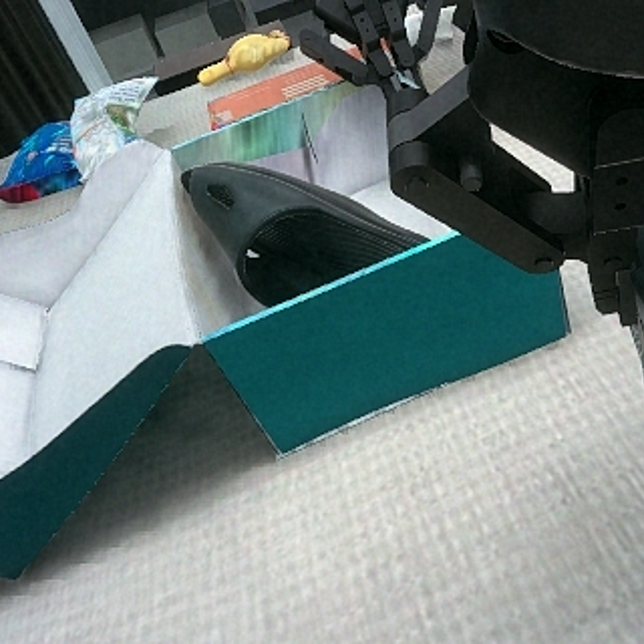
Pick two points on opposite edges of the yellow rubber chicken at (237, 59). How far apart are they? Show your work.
Actual size ≈ 13.2 cm
Endpoints: (199, 79), (285, 36)
Size in the image = sqrt((285 - 199)^2 + (79 - 36)^2) = 96 px
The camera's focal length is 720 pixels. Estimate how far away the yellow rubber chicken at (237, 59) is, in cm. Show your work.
Distance = focal length * actual size / size in the image = 720 * 13.2 / 96 = 99.0 cm
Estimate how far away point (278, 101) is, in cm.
72.3
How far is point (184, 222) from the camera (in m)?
0.497
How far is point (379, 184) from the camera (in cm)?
64.9
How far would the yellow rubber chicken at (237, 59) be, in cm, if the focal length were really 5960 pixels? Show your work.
Distance = focal length * actual size / size in the image = 5960 * 13.2 / 96 = 819.5 cm
